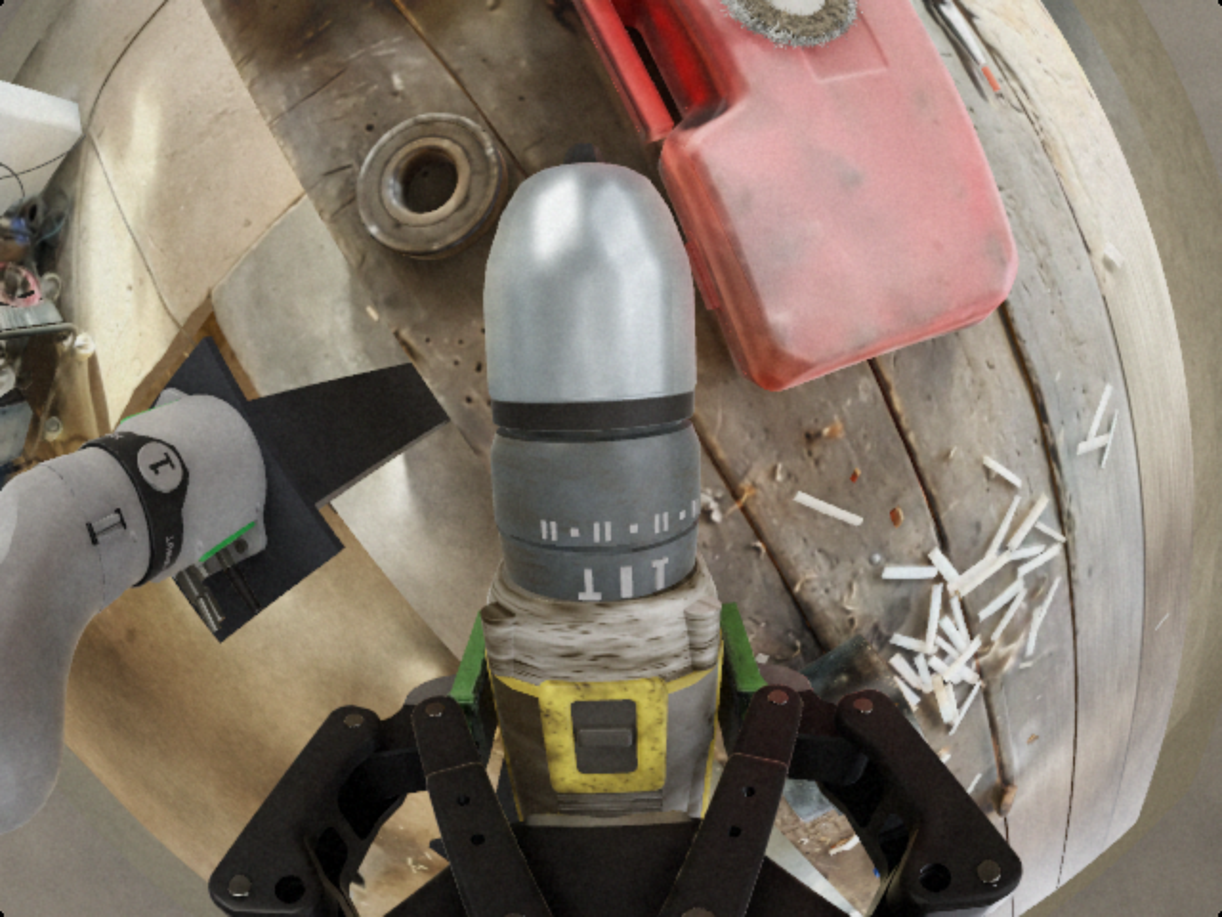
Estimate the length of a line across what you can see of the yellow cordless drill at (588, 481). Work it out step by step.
True size ~ 4.0 cm
Edge pixels: (492, 483), (700, 479)
Apparent size = sqrt((700 - 492)**2 + (483 - 479)**2) = 208 px
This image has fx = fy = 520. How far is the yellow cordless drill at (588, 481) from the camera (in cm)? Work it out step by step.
Distance from the camera = focal length * true size / apparent size = 520 * 4.0 / 208 = 10.0 cm
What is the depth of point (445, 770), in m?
0.08
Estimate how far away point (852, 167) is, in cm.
26.6
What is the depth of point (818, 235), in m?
0.28
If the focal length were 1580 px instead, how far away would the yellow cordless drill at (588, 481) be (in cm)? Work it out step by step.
Distance from the camera = focal length * true size / apparent size = 1580 * 4.0 / 208 = 30.4 cm
